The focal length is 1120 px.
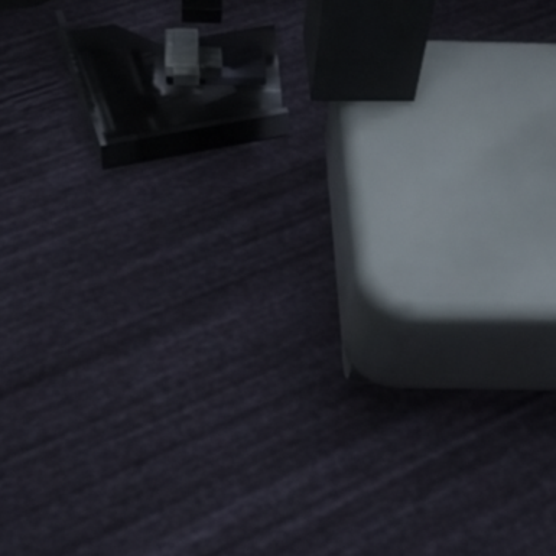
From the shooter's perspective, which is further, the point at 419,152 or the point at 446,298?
the point at 419,152

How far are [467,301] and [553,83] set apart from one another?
42.9 centimetres

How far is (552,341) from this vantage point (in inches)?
53.00

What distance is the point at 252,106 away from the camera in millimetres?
1840

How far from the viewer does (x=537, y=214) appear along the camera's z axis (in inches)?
55.49

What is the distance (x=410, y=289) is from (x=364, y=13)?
0.361m

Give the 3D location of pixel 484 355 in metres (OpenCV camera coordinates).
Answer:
(0.249, 0.094, 1.364)

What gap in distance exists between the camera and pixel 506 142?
1.493 metres

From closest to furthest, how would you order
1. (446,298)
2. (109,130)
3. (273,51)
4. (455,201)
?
(446,298) < (455,201) < (109,130) < (273,51)

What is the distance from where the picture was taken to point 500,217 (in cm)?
140.2

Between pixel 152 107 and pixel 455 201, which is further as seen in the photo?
pixel 152 107

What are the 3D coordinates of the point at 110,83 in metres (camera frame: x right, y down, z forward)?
(-0.276, -0.321, 1.855)

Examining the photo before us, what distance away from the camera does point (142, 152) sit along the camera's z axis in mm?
1729

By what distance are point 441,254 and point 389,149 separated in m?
0.187

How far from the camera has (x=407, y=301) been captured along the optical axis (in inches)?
51.46

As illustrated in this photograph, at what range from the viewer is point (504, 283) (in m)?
1.331

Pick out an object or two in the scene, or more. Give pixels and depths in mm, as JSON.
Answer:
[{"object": "grey stepped block", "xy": [179, 39], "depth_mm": 1867}, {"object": "black tray", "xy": [124, 135], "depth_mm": 1776}]

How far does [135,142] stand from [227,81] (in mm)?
235
